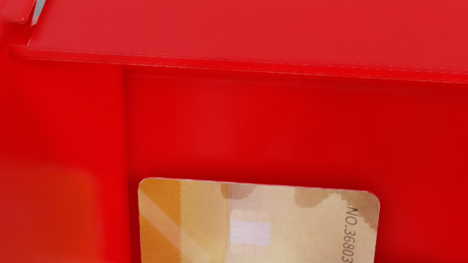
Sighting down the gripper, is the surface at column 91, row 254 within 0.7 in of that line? No.
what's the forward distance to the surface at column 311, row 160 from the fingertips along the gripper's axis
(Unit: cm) 3.5
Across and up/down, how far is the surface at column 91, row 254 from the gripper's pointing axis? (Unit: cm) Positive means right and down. (-3.2, 1.4)
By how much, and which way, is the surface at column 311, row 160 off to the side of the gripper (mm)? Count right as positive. 16
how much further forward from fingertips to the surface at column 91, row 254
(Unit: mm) 16
